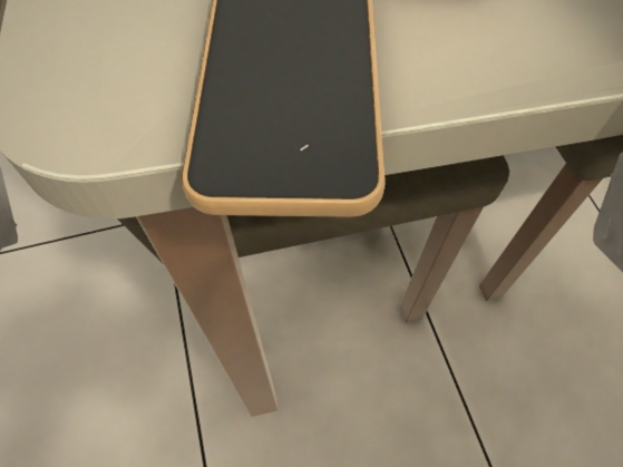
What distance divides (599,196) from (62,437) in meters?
1.146

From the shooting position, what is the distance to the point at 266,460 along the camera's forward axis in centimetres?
84.1

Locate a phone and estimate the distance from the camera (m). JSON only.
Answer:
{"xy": [311, 80], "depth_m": 0.210}

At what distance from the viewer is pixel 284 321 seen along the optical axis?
3.138 feet

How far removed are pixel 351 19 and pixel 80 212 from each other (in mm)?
148

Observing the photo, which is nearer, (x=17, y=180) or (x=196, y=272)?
(x=196, y=272)

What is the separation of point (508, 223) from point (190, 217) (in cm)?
89.7

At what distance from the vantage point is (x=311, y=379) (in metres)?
0.904

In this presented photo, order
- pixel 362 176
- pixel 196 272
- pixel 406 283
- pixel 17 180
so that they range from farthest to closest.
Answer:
pixel 17 180 → pixel 406 283 → pixel 196 272 → pixel 362 176

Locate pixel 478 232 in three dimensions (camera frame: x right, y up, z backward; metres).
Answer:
(0.349, 0.002, -1.050)

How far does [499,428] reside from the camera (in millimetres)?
863

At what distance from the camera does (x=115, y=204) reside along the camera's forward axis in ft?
0.711

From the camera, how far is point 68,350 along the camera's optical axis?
0.931 meters

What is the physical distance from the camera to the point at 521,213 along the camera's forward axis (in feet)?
3.520

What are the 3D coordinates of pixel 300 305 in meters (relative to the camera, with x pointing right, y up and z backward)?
(-0.021, -0.138, -0.971)

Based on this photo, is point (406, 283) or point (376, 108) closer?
point (376, 108)

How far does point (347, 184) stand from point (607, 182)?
113.7 centimetres

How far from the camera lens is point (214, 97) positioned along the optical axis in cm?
20.5
